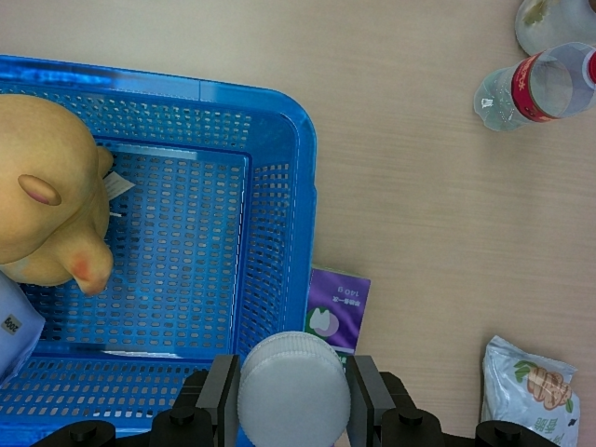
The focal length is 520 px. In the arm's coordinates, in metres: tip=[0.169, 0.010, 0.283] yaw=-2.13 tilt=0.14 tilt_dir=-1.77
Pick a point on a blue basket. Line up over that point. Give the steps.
Blue basket: at (272, 115)
Going straight down, the gripper lands at: (241, 254)
Gap right in the image ~ 0.019 m
Gap up in the image ~ 0.115 m
Image right, in the arm's axes = (cos(yaw), sin(yaw)) = (cos(-2.13), sin(-2.13)) = (-0.531, -0.848)
Image up, in the arm's axes = (-sin(yaw), cos(yaw)) = (0.848, -0.531)
Move = gap right * image right + gap up * image up = 0.019 * (-0.531, -0.848) + 0.115 * (0.848, -0.531) = (0.087, -0.077) m
Target = tip + move = (0.169, 0.010) + (0.087, -0.077) = (0.256, -0.067) m
Length of the move = sqrt(0.087**2 + (-0.077)**2) = 0.116 m
Lined up before moving (within 0.02 m)? 0.116 >= 0.02, so no
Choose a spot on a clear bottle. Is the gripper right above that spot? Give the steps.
Clear bottle: at (542, 87)
Going straight down, the gripper lands at: (241, 254)
Gap right in the image ~ 0.227 m
Gap up in the image ~ 0.142 m
Image right, in the arm's axes = (cos(yaw), sin(yaw)) = (cos(-2.13), sin(-2.13)) = (-0.531, -0.848)
Image up, in the arm's axes = (-sin(yaw), cos(yaw)) = (0.848, -0.531)
Move = gap right * image right + gap up * image up = 0.227 * (-0.531, -0.848) + 0.142 * (0.848, -0.531) = (0.000, -0.268) m
Target = tip + move = (0.169, 0.010) + (0.000, -0.268) = (0.169, -0.258) m
Length of the move = sqrt(0.000**2 + (-0.268)**2) = 0.268 m
Lined up (within 0.02 m)? 0.268 >= 0.02, so no
